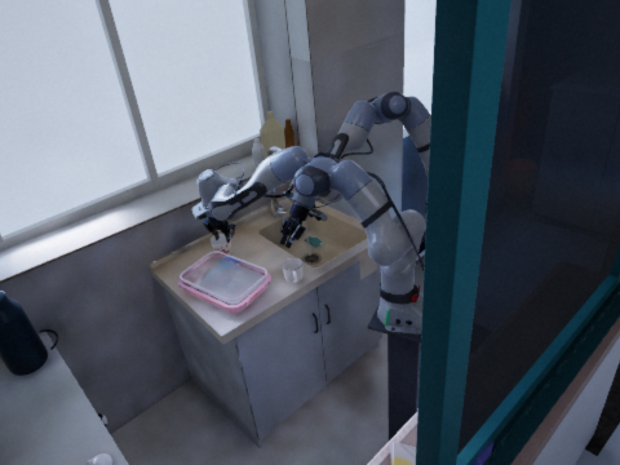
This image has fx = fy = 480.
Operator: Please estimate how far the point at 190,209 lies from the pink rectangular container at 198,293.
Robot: About 0.47 metres.
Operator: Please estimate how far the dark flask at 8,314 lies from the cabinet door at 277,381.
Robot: About 1.05 metres.
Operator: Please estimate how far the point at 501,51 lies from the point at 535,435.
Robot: About 1.07 metres.
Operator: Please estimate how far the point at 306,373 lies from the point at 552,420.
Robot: About 1.09 metres.
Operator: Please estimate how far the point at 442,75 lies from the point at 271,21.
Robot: About 1.86 metres.
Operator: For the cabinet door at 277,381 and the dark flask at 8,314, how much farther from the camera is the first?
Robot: About 0.47 metres.
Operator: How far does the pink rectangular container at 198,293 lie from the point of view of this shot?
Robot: About 1.85 metres.
